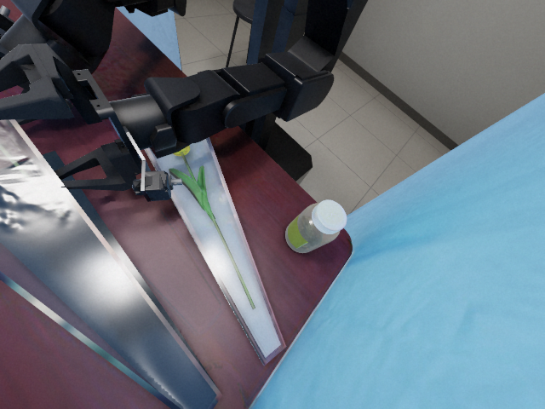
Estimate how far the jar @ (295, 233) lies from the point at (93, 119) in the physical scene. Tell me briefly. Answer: The actual distance between the point at (93, 119) and the jar @ (295, 233) is close to 290 millimetres.
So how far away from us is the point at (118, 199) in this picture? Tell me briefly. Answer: The camera sees the point at (118, 199) at a depth of 298 millimetres.
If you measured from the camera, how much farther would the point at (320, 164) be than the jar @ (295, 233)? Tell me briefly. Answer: With the jar @ (295, 233) set to zero depth, the point at (320, 164) sits at 1197 millimetres.
